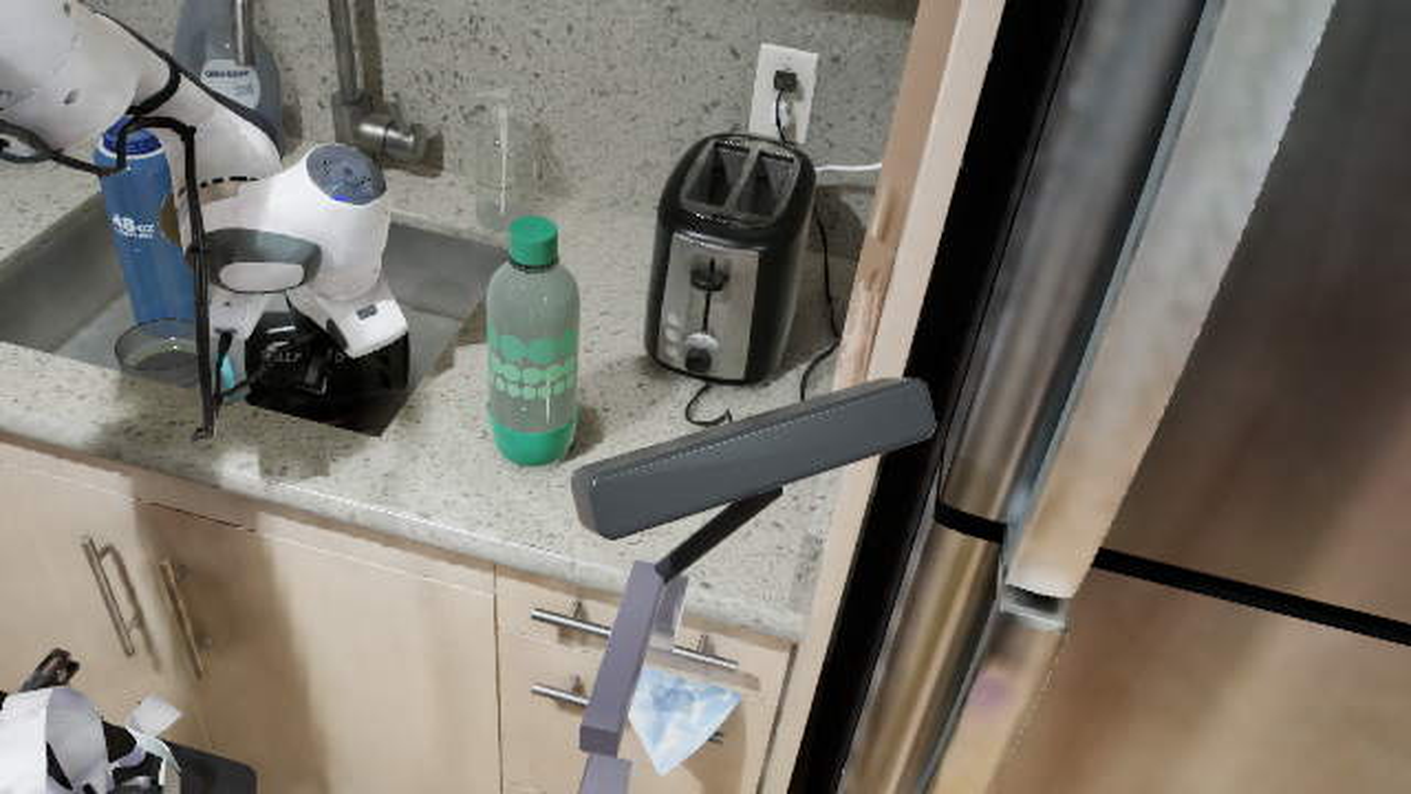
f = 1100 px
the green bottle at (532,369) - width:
0.082 m.
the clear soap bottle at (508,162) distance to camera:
1.342 m.
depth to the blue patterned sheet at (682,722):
1.095 m.
